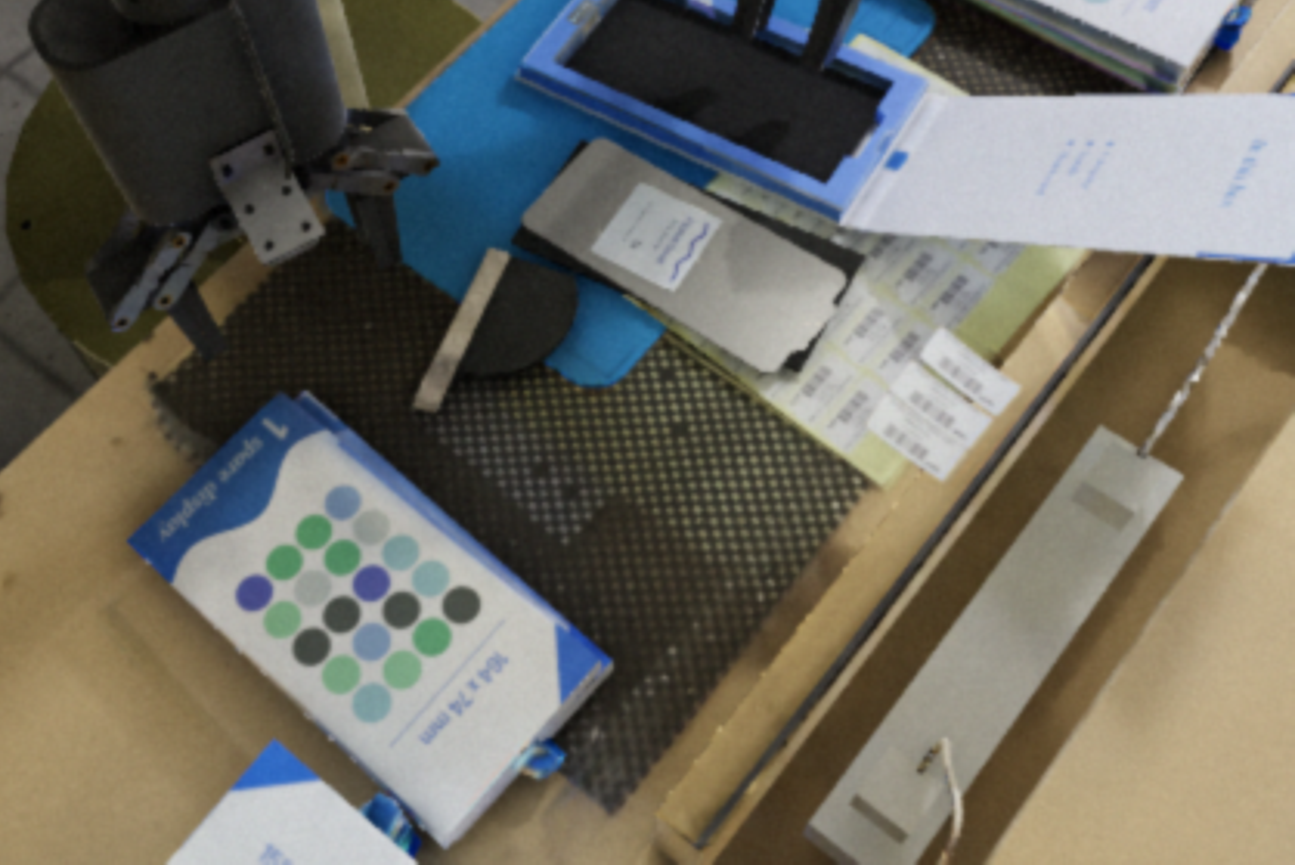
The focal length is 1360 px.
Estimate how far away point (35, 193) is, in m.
1.439
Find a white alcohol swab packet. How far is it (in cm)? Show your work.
Location: (670, 227)
Edges: (616, 215), (696, 255)
Apparent span = √((696 − 616)² + (255 − 215)²) = 89 px
Physical span ≈ 5.0 cm
Distance from the camera = focal length × physical span / apparent span = 1360 × 5.0 / 89 = 76.4 cm
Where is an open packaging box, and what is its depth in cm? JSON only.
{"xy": [1160, 156], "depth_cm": 63.9}
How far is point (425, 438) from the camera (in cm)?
69.4
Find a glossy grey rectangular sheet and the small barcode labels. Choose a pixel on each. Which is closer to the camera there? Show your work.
Glossy grey rectangular sheet: at (751, 296), depth ≈ 70.4 cm
Small barcode labels: at (958, 423), depth ≈ 60.5 cm
Depths: 60.5 < 70.4
Closer to the camera: small barcode labels
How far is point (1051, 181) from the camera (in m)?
0.666
